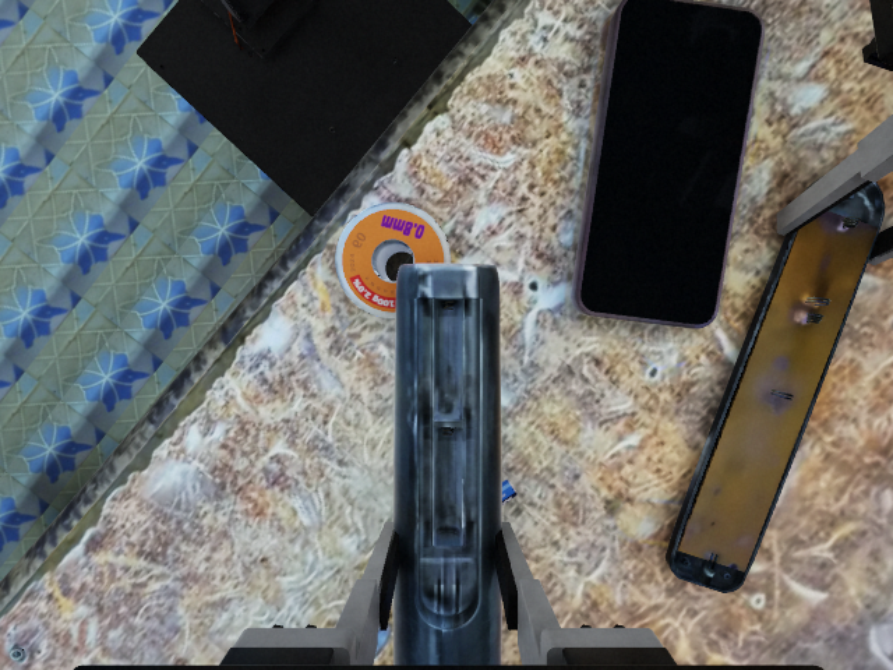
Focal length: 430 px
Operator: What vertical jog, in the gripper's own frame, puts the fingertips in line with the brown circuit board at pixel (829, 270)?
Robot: 11.7 cm up
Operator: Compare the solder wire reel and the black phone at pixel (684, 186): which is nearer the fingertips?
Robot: The solder wire reel
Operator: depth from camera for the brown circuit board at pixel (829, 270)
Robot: About 22.8 cm
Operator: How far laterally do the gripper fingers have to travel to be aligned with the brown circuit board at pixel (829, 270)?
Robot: 20.4 cm right
